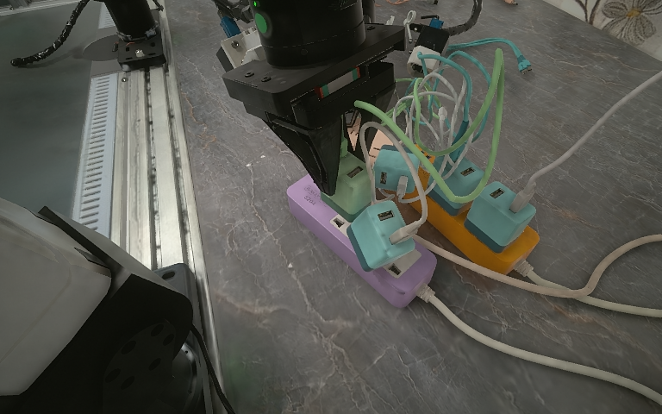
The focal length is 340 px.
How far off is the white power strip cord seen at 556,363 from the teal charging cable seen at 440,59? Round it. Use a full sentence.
As the crow flies, the teal charging cable seen at 440,59 to the white power strip cord seen at 556,363 is 26 cm.
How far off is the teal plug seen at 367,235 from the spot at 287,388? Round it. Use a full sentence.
As the crow flies, the spot at 287,388 to the teal plug seen at 367,235 is 13 cm.
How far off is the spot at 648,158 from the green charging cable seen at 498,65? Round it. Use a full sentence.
As the crow flies, the green charging cable seen at 498,65 to the spot at 648,158 is 35 cm.
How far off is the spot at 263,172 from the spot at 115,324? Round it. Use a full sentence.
As the crow flies, the spot at 115,324 to the spot at 263,172 is 28 cm.
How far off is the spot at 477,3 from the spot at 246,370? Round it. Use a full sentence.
As the crow flies, the spot at 246,370 to the spot at 477,3 is 47 cm.
